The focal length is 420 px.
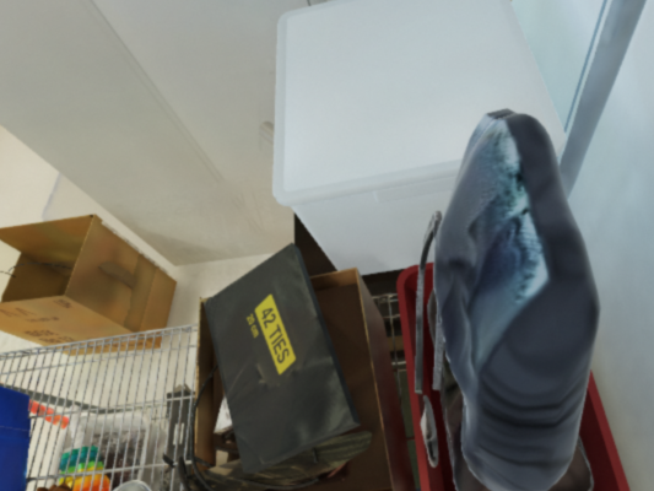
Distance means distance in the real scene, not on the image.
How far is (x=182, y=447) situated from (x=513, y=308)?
1.247 metres

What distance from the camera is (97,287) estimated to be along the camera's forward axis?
1468 mm

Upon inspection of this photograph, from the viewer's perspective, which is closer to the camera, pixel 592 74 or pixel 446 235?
pixel 446 235

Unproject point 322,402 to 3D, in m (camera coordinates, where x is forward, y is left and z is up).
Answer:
(0.456, 0.004, -0.177)

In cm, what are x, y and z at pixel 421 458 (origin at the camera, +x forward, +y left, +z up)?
(46.4, -11.2, -25.3)

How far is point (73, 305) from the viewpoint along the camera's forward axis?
139.9cm

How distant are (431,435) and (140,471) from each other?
3.712ft

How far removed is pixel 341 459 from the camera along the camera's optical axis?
491 millimetres

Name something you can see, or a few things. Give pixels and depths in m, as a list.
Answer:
- large cardboard box [400, 468]: 0.531 m
- black flat box [282, 365]: 0.508 m
- dark cables [322, 460]: 0.491 m
- carton [96, 301]: 1.454 m

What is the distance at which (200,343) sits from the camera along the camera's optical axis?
2.052 ft

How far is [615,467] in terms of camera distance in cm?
40.5

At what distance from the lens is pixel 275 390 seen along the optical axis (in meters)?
0.494

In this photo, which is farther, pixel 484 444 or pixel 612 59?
pixel 612 59

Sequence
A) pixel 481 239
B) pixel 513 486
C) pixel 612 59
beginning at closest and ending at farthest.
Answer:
pixel 481 239
pixel 513 486
pixel 612 59

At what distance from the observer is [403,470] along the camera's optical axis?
1.786 feet

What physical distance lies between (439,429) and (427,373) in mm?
93

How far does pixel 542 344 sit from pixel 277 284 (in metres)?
0.383

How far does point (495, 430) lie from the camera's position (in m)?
0.313
